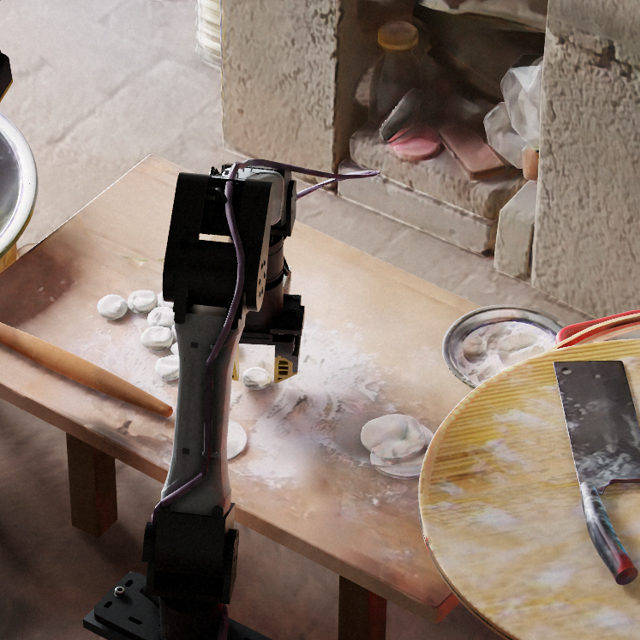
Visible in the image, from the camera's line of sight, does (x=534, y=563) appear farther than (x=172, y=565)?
No

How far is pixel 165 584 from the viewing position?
2.792m

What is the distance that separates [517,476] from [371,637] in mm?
540

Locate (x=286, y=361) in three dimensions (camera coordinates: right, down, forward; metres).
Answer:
(-0.036, 0.045, 3.096)

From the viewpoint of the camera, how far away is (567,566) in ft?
8.513

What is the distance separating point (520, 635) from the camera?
253.1 centimetres

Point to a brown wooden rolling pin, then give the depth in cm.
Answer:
(44, 351), 314.8 cm

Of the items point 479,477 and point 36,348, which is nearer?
point 479,477

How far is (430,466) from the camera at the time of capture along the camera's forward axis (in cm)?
269.1

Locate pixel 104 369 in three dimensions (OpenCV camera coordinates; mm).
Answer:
(-233, 54, 3130)

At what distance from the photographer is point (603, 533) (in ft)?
8.518

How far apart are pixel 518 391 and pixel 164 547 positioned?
37.0cm

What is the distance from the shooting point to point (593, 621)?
2.544 metres

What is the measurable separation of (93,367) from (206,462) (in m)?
0.425

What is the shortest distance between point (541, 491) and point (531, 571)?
103 millimetres

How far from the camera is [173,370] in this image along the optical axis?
3.144 meters

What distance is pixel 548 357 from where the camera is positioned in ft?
9.211

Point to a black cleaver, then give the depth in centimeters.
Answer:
(593,426), 272.8 centimeters
